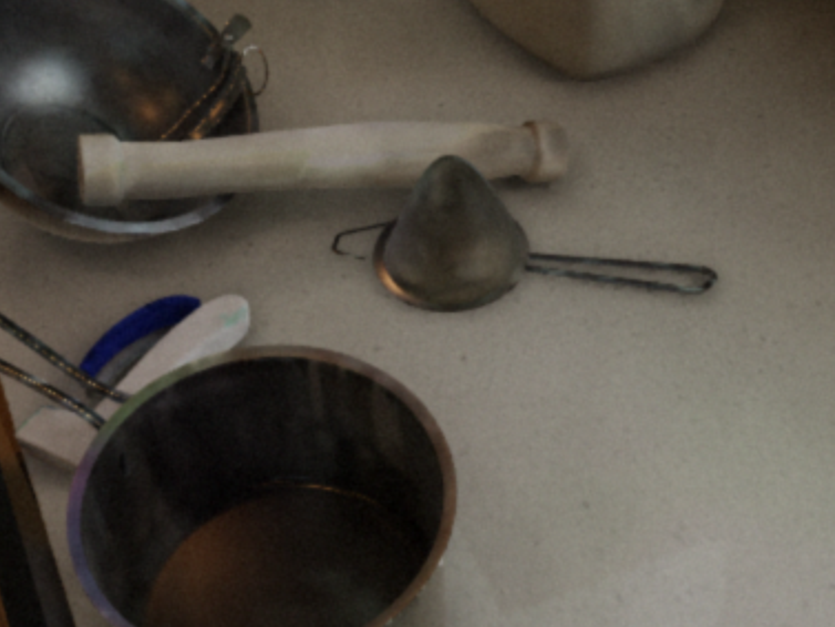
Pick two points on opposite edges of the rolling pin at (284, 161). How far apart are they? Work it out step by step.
Physical span ≈ 28.9 cm
Edge pixels: (77, 171), (568, 148)
Apparent span = √((568 − 77)² + (171 − 148)²) = 492 px
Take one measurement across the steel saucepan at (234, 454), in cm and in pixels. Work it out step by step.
Physical span ≈ 16.2 cm
Edge pixels: (70, 554), (378, 367)
Apparent span = √((378 − 70)² + (554 − 367)²) = 360 px
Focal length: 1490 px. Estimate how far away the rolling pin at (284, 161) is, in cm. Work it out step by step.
Distance from the camera = focal length × physical span / apparent span = 1490 × 28.9 / 492 = 87.5 cm
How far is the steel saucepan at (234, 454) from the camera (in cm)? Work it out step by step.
Distance from the camera = focal length × physical span / apparent span = 1490 × 16.2 / 360 = 67.0 cm
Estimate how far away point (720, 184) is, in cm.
90.8
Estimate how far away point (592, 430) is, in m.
0.790
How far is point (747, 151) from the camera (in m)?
0.926
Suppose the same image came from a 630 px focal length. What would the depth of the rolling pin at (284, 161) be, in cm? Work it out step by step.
Distance from the camera = focal length × physical span / apparent span = 630 × 28.9 / 492 = 37.0 cm
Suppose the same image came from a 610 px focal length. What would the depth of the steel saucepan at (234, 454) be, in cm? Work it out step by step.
Distance from the camera = focal length × physical span / apparent span = 610 × 16.2 / 360 = 27.4 cm
